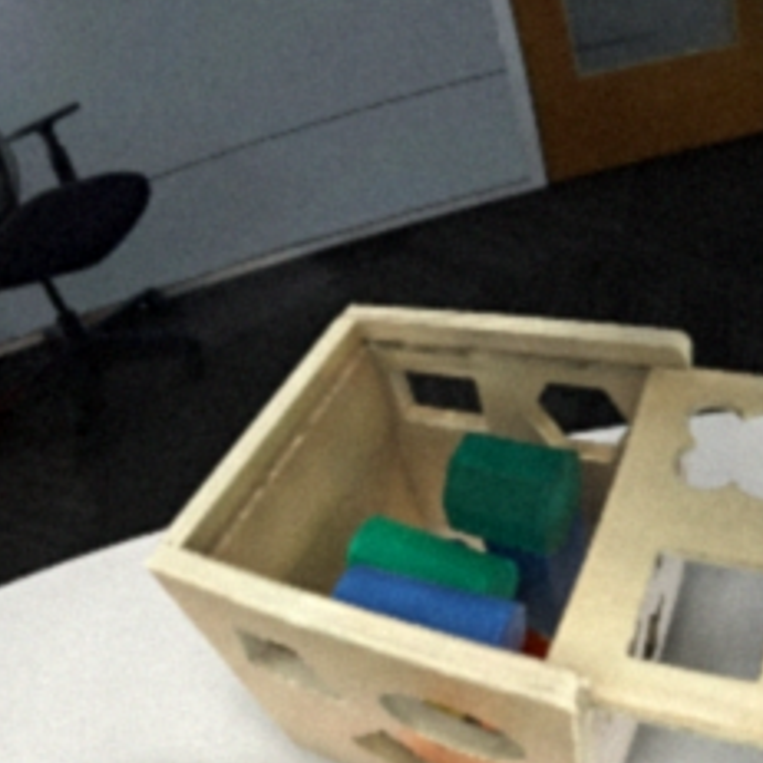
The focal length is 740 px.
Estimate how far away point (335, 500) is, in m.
0.294
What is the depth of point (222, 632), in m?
0.231
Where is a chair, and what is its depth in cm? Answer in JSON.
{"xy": [8, 255], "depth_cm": 159.3}
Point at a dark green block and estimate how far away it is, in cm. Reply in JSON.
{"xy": [493, 473], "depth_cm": 25.0}
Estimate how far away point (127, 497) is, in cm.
159.2
